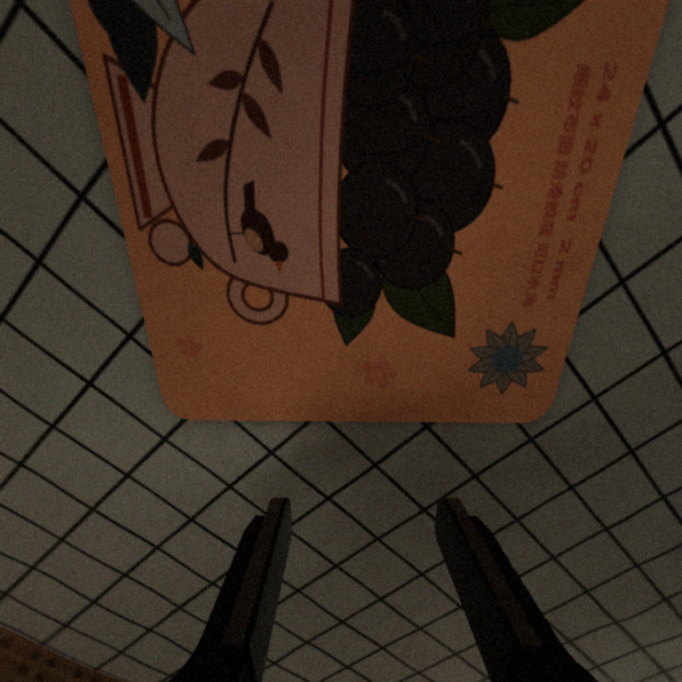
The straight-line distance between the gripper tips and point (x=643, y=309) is 6.5in.
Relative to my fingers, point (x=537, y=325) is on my right.
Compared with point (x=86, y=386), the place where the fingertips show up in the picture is lower.
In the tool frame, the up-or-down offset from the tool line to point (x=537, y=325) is 2.9in up.
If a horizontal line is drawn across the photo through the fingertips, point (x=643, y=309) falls above it.
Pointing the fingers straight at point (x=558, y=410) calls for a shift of 4.3in to the right and 1.0in up.
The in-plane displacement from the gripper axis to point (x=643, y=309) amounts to 5.4in to the right and 3.2in up.
